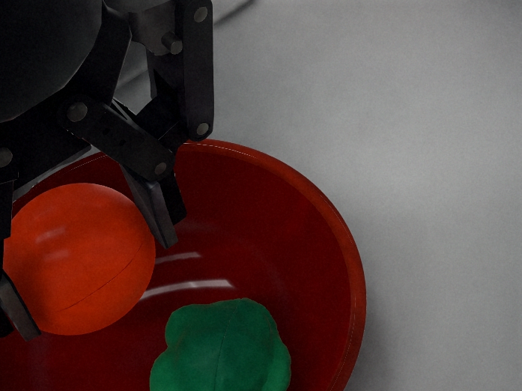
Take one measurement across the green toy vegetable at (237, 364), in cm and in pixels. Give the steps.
Actual span ≈ 4.9 cm
Endpoints: (153, 364), (290, 364)
Apparent span = 290 - 153 = 137 px
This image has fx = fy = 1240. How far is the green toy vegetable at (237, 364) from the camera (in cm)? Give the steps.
Depth = focal length · actual span / apparent span = 1240 · 4.9 / 137 = 44.4 cm
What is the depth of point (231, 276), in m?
0.508
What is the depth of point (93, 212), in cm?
43.2
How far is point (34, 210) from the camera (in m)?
0.435
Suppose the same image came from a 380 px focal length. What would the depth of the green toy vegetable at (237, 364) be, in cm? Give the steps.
Depth = focal length · actual span / apparent span = 380 · 4.9 / 137 = 13.6 cm
